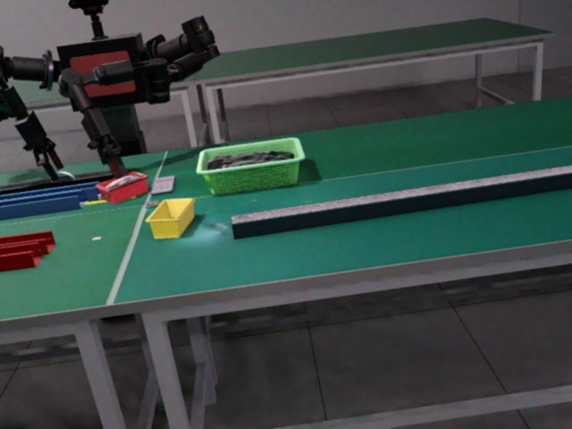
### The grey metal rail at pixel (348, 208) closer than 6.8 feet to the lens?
Yes.

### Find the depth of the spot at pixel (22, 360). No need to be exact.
Around 7 feet.

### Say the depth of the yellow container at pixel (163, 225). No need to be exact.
That's 5 feet.

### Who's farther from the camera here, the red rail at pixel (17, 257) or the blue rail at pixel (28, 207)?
Probably the blue rail.

